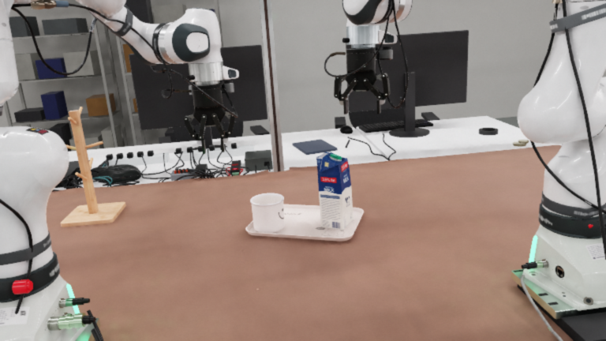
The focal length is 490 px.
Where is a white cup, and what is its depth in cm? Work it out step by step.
Position in the image: (266, 213)
Edge pixels: (252, 213), (284, 212)
Span in pixels = √((284 - 252)² + (213 - 212)²) = 32 px
Physical span ≈ 8.7 cm
Depth = focal length · physical span / span in pixels = 490 · 8.7 / 32 = 133.2 cm
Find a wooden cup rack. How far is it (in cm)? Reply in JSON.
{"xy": [95, 209], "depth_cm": 157.3}
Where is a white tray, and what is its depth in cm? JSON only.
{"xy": [297, 222], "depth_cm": 141.7}
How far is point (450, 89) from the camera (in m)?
2.42
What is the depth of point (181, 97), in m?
2.28
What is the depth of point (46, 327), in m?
0.84
